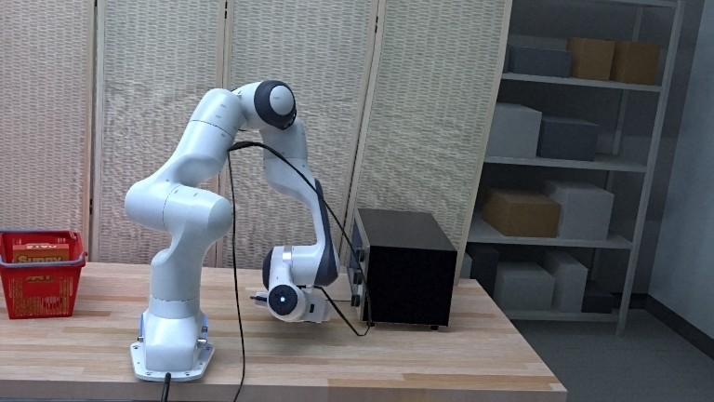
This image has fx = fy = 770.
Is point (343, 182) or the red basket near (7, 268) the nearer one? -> the red basket near (7, 268)
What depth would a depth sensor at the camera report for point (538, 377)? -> about 1.86 meters
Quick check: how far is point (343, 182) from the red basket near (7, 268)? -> about 1.01 meters
